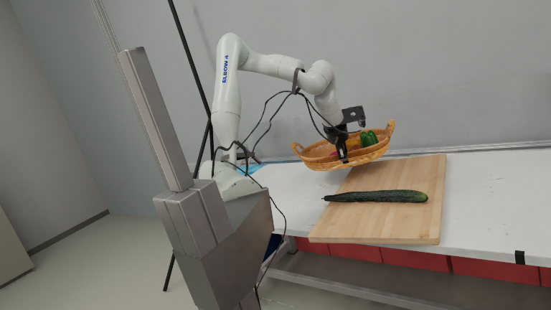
(1) How far off is the dark green cucumber @ (x=371, y=196) from whoever took this picture? Use cm.
Solution: 106.7 centimeters
(2) Can you estimate how far the dark green cucumber @ (x=371, y=196) is from the spot at pixel (x=421, y=195)? Use cm.
Solution: 15.1 centimeters
(3) Does the spot at pixel (x=239, y=51) sit beyond the 50 centimeters mark from the camera?
Solution: yep
(4) Can you estimate how far the spot at pixel (x=239, y=51) is from the wooden cutting board @ (x=367, y=216)? Use cm.
Solution: 64.4 centimeters
(5) Depth to the wooden cutting board @ (x=367, y=216), please. Use cm.
Solution: 100.7 centimeters
